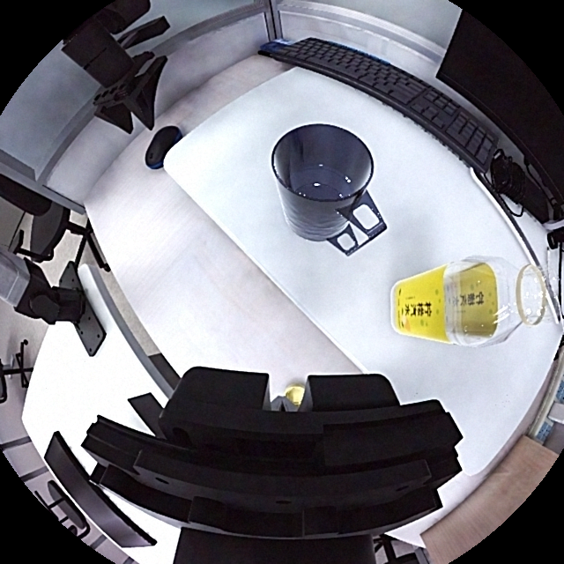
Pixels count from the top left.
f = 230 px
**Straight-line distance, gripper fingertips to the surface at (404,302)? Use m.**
About 0.129 meters

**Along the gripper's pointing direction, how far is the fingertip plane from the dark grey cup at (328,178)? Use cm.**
About 11.9 centimeters

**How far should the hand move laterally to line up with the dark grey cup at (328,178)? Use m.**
0.042 meters right

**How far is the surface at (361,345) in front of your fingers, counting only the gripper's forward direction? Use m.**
About 0.073 meters

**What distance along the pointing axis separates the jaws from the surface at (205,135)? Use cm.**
About 22.0 centimeters

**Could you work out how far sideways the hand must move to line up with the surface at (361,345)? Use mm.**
79 millimeters right

